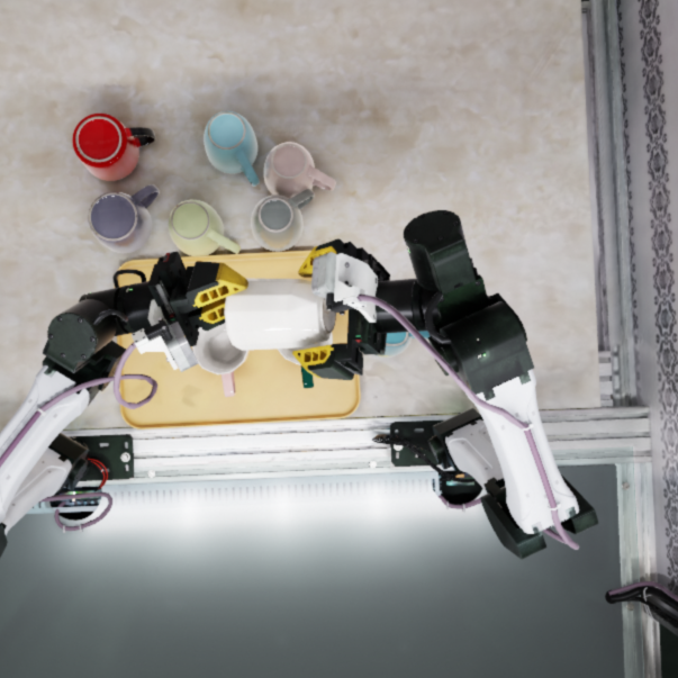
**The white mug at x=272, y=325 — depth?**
3.1 ft

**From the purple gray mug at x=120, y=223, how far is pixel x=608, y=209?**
2.6 ft

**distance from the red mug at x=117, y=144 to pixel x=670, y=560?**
3.4 ft

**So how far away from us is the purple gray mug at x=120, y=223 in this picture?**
4.1 ft

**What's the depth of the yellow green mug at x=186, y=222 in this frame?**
4.0 ft

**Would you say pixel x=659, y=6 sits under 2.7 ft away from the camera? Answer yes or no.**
no

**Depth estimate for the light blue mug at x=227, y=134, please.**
4.1 ft

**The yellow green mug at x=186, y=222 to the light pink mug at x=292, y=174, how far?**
0.6 ft

